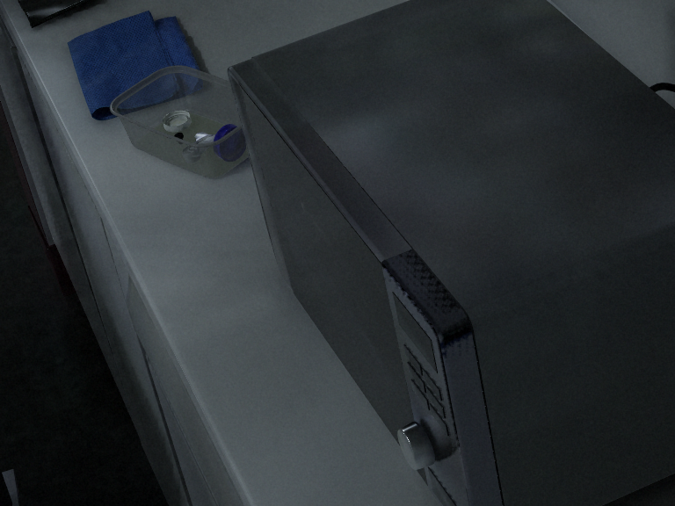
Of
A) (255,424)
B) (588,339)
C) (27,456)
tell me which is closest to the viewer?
(588,339)

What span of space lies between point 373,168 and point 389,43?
0.631 ft

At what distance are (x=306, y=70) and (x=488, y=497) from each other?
0.43 m

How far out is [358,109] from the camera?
5.234ft

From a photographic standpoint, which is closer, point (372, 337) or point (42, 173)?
point (372, 337)

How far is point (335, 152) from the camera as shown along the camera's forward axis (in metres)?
1.55

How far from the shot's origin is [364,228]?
1.46 meters

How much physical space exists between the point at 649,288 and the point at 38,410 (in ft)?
6.39

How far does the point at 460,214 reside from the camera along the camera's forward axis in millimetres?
1451

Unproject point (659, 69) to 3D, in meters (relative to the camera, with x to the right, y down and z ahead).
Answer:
(0.334, -0.190, 1.947)

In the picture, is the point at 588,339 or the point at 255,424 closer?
the point at 588,339

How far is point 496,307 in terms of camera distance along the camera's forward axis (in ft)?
4.46

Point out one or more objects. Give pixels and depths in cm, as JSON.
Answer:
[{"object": "clear cap", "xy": [178, 117], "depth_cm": 212.2}]

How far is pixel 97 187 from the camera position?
6.710 feet

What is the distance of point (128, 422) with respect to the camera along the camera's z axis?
122.96 inches

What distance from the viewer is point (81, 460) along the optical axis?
306.7cm

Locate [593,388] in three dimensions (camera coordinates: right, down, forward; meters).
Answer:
(0.196, 0.104, 1.435)

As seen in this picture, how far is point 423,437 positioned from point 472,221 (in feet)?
0.58
